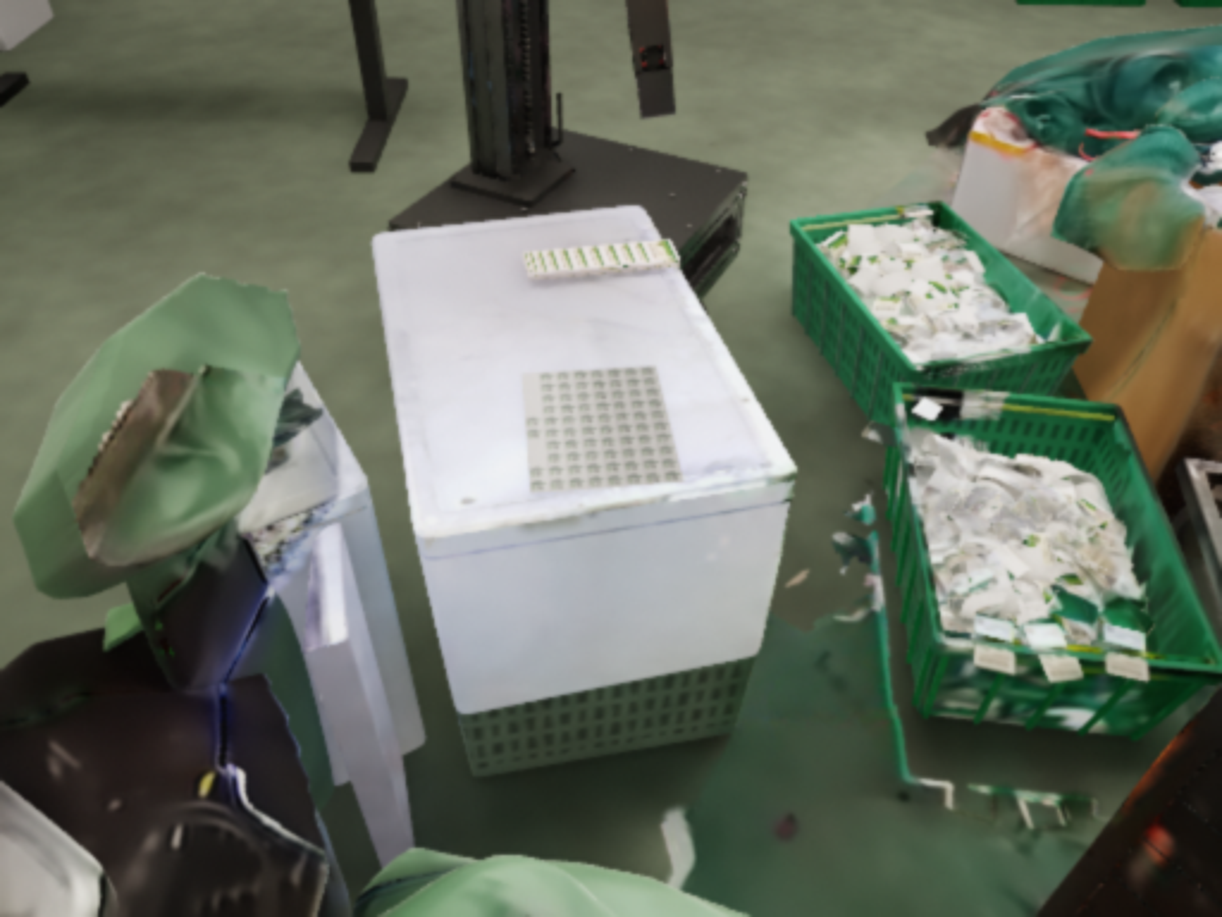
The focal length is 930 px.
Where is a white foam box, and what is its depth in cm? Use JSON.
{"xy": [488, 581], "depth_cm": 93.2}
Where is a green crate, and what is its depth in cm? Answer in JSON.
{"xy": [1044, 686], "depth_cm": 133.0}
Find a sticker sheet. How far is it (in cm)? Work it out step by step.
Location: (621, 433)
Edge pixels: (525, 433), (670, 423)
Size in the image = sqrt((670 - 525)^2 + (433 - 423)^2) = 145 px
Physical size: about 15.4 cm
Depth = focal length * physical size / size in the image = 930 * 15.4 / 145 = 98.8 cm
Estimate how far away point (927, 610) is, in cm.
131.9
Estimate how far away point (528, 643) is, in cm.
101.6
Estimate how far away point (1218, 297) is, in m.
1.495
